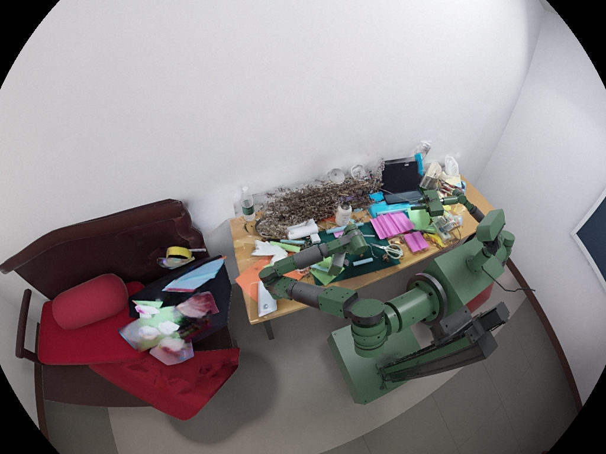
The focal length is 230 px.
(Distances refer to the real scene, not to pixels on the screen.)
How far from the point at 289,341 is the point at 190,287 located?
2.784 ft

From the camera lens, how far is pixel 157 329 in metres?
0.95

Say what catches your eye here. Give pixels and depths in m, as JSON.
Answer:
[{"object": "white thermos flask", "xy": [341, 211], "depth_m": 1.149}, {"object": "white paper roll", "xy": [293, 234], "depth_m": 1.123}]

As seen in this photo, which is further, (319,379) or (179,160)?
(319,379)

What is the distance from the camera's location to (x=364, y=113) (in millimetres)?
1033

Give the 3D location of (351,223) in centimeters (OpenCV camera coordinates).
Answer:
(26.9, -2.1, 124.3)

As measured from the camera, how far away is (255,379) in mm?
1283

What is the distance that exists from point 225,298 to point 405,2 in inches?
65.70

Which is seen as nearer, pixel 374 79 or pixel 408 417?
pixel 374 79

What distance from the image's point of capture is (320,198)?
1.26 metres

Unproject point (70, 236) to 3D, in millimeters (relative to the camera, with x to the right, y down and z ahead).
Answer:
(-1208, 51, 754)

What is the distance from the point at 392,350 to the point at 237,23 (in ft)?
5.92

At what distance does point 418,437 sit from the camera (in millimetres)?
977

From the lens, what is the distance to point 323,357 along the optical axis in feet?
4.63

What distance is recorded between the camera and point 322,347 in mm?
1464

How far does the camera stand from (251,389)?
4.036 feet

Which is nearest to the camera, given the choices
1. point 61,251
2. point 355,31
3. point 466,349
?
point 466,349

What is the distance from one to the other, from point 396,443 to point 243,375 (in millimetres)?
1183
